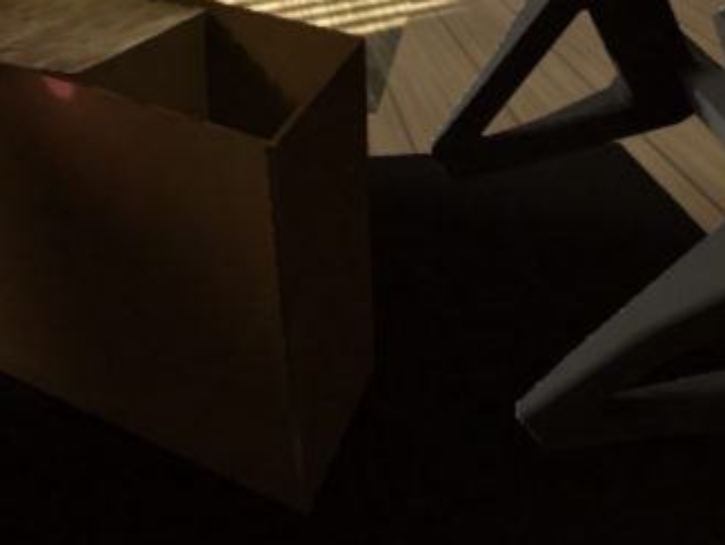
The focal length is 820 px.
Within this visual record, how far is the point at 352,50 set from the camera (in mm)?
446

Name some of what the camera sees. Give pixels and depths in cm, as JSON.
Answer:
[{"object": "brown cardboard box", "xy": [190, 292], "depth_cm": 43.9}]

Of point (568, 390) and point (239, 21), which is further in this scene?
point (239, 21)

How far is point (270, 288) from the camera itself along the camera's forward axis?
402mm

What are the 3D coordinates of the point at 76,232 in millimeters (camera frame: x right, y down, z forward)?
(-155, -22, 471)

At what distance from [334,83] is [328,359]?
156mm

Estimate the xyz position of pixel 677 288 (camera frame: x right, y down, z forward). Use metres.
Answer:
(0.055, 0.003, 0.137)

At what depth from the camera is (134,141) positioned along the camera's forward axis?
0.407m

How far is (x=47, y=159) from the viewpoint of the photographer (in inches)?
17.86

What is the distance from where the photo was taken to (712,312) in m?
0.132

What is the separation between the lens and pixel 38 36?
18.90 inches

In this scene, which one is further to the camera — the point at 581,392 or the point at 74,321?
the point at 74,321

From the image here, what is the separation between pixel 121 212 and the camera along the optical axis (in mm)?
440

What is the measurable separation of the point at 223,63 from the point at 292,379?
218mm

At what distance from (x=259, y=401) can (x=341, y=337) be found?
0.070 meters

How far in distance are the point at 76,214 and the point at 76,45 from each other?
0.302 ft

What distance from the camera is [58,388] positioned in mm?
569

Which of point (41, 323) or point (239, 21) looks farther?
point (41, 323)
